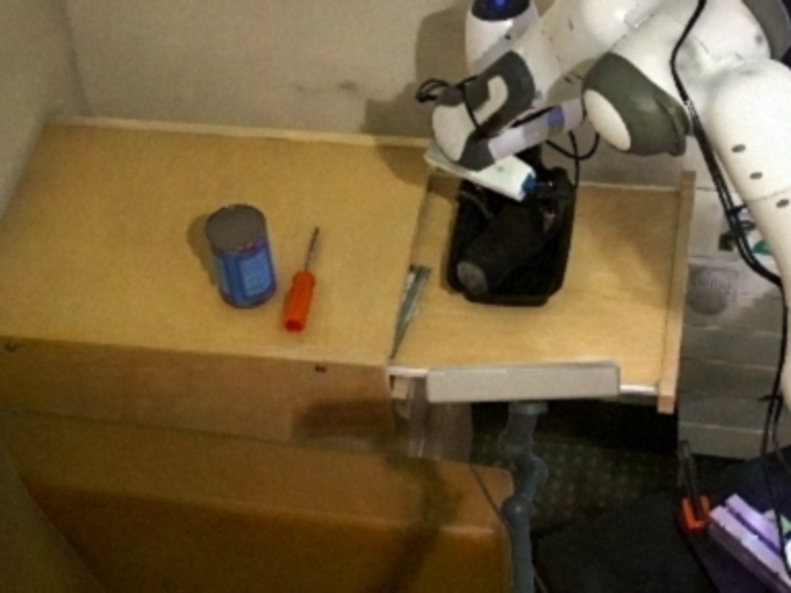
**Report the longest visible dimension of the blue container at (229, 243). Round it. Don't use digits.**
Thirteen centimetres.

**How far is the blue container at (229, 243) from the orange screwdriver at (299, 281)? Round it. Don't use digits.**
Eleven centimetres.

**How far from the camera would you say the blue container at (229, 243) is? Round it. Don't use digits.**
Two hundred fifty-three centimetres.

